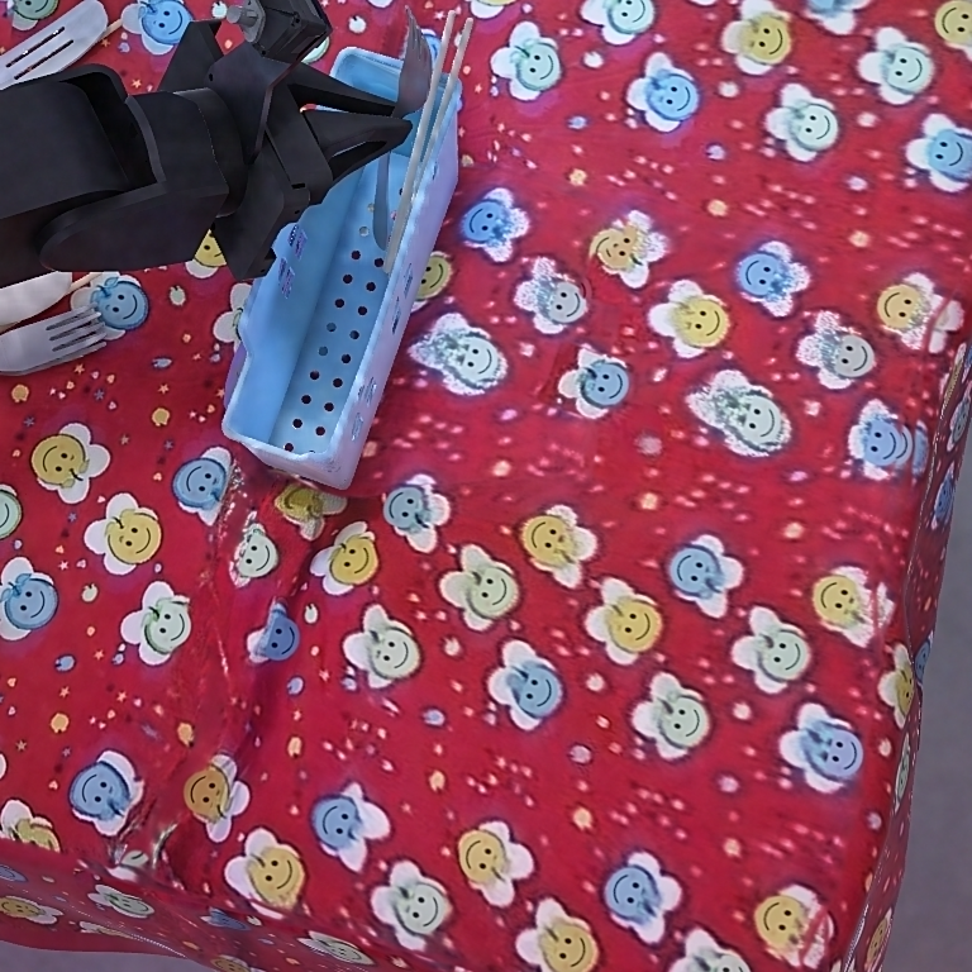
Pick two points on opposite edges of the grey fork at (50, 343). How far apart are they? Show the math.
Actual size: about 2.2 cm
Opposite edges: (43, 320), (56, 359)
Apparent size = sqrt((56 - 43)^2 + (359 - 320)^2) = 41 px
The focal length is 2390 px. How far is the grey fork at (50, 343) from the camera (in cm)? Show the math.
Distance from the camera = focal length * actual size / apparent size = 2390 * 2.2 / 41 = 128.2 cm
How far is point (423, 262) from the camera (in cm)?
126.4
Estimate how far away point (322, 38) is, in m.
1.00
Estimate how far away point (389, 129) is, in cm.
109.7
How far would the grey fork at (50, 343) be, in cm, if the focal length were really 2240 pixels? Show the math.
Distance from the camera = focal length * actual size / apparent size = 2240 * 2.2 / 41 = 120.2 cm
